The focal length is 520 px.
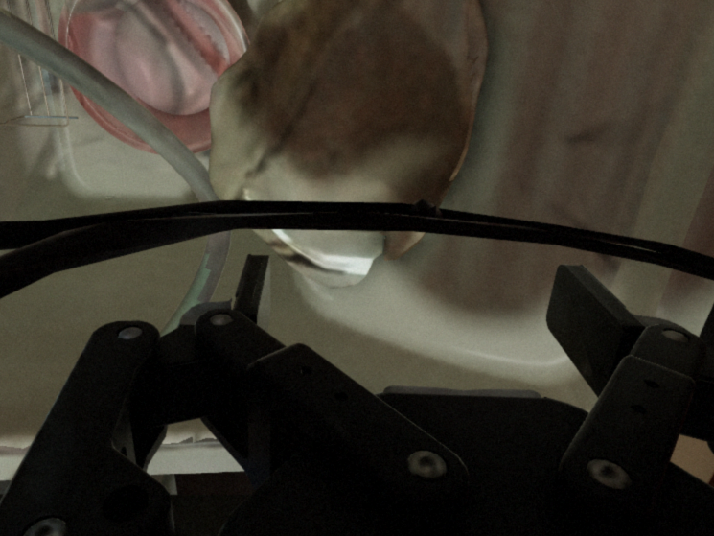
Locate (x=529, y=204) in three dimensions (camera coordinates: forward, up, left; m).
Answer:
(0.294, 0.035, -0.093)

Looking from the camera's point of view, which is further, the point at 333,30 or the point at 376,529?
the point at 333,30

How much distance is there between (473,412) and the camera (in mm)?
97

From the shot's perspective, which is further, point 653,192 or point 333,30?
point 653,192

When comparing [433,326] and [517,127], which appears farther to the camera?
[433,326]

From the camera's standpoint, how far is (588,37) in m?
0.251

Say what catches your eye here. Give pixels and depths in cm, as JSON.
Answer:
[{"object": "rag", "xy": [376, 103], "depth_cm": 25.9}]

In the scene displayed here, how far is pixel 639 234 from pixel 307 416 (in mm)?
260

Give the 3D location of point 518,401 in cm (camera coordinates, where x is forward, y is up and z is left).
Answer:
(10.1, -2.5, -3.0)

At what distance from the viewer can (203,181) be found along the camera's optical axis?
307mm

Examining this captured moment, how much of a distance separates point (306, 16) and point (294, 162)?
0.071 metres

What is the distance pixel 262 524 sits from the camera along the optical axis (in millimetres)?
72

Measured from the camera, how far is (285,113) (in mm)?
264

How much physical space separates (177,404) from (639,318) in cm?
11.3

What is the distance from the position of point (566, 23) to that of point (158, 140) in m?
0.218

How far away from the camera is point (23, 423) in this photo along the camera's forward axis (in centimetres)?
27.4

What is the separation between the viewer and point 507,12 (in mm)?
255

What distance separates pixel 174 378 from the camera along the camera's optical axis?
10.7 cm
